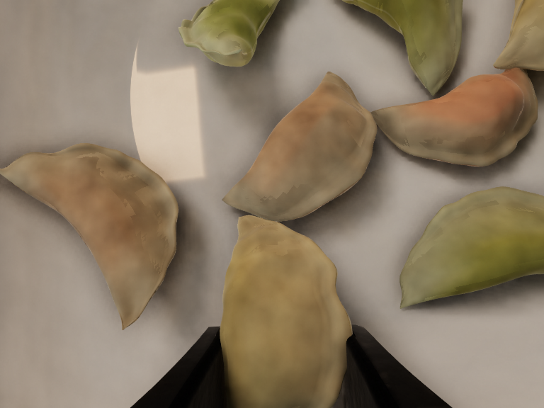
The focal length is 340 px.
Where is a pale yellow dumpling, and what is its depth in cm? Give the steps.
Pixel: (292, 287)
Edges: (223, 311), (346, 311)
Size in the image = 346 - 223 = 123 px
Real size ≈ 2.7 cm
Distance = focal length * real size / size in the image = 340 * 2.7 / 123 = 7.5 cm
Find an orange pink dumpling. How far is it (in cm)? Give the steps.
Pixel: (465, 120)
Edges: (400, 148), (537, 101)
Size in the image = sqrt((537 - 400)^2 + (148 - 101)^2) = 145 px
Real size ≈ 4.5 cm
Distance = focal length * real size / size in the image = 340 * 4.5 / 145 = 10.6 cm
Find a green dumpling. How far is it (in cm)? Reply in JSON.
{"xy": [510, 236], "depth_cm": 8.8}
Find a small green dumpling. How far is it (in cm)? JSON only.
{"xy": [223, 26], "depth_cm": 10.0}
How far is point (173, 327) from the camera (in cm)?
10.6
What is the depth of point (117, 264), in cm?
9.2
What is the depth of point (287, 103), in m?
0.123
